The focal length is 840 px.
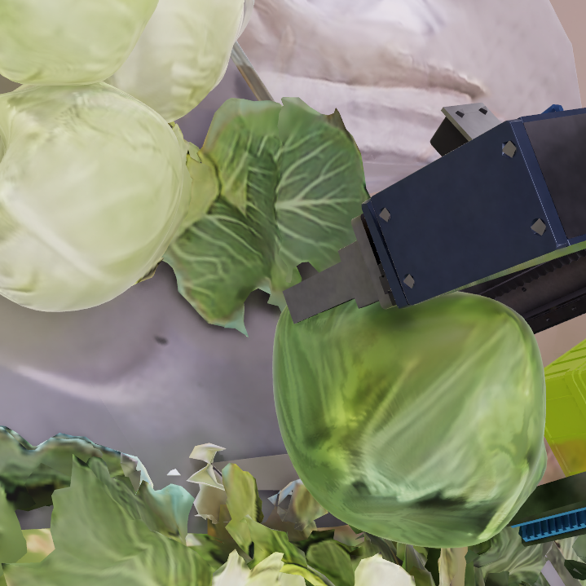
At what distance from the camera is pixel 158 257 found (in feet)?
1.81

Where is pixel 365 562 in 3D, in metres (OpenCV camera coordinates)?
(0.036, 0.132, 0.412)

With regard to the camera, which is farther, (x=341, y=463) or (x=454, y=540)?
(x=454, y=540)

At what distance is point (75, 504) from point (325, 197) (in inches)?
12.11

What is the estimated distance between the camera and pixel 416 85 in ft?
2.71

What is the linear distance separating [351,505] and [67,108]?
24.1 cm

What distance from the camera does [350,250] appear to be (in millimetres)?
361

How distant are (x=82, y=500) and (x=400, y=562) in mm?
192

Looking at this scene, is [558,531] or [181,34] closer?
[558,531]

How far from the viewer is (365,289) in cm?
35.9

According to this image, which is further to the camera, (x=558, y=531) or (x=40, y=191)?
(x=558, y=531)

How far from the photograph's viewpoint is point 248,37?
2.582 feet

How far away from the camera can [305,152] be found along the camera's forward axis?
62.5 cm

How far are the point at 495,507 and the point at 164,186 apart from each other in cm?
23.2

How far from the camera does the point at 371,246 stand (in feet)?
1.06

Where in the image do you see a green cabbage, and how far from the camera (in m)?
(456, 439), 0.366 m

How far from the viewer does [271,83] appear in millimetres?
796

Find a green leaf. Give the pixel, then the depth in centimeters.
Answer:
(297, 198), 63.0 centimeters

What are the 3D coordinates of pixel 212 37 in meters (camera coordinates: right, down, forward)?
(-0.050, -0.158, 0.522)
